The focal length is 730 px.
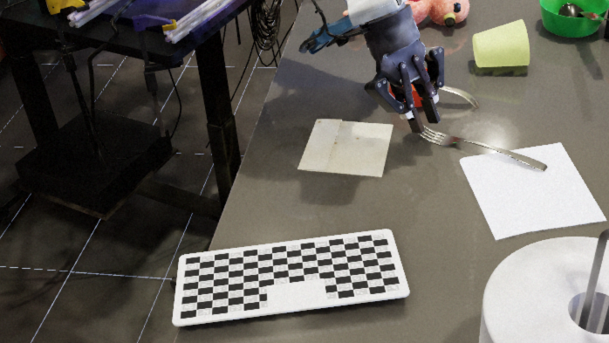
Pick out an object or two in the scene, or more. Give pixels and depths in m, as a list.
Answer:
- yellow-green cup [513, 53]: 1.192 m
- checkerboard sheet [277, 267]: 0.898 m
- silver utensil [537, 164]: 1.019 m
- cream folded sheet [354, 150]: 1.089 m

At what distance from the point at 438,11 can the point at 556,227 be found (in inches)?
21.77

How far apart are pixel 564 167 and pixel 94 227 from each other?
5.704 ft

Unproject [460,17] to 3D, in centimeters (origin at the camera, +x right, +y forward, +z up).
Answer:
(28.6, 134.0, 28.2)

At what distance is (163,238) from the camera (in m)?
2.321

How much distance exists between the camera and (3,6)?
1777 mm

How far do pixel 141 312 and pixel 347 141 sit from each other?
3.942 feet

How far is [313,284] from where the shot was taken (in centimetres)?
86.5

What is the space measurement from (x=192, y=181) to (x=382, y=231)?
1.667 meters

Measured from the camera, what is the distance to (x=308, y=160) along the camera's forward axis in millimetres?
1079

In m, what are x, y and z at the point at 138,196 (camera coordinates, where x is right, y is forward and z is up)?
(-0.567, 2.495, -0.086)

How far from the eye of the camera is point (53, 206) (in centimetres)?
249.4

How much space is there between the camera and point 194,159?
8.638ft

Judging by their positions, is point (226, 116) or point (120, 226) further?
point (120, 226)

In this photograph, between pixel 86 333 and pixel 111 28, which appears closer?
pixel 111 28

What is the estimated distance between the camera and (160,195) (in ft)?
7.632

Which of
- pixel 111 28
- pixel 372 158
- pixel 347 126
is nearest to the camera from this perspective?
pixel 372 158

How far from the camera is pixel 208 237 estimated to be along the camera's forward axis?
2306 millimetres
